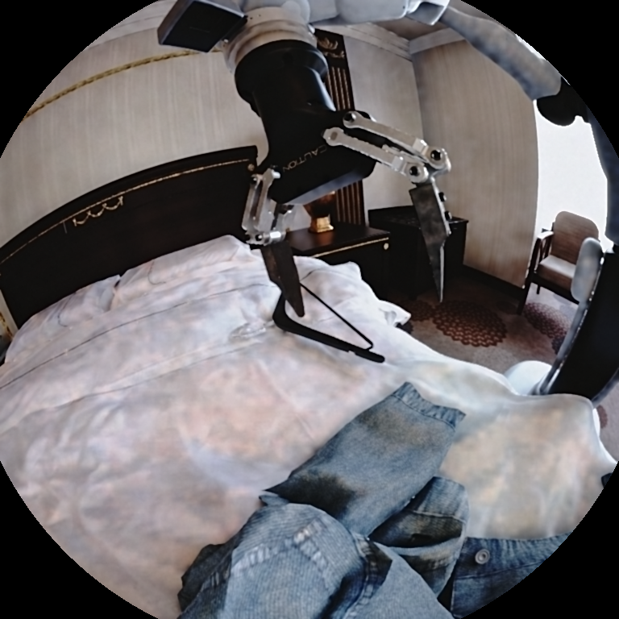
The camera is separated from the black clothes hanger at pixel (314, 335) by forty-five centimetres.
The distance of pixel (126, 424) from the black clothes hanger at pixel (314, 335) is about forty centimetres.
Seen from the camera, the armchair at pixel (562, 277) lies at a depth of ninety-five centimetres.
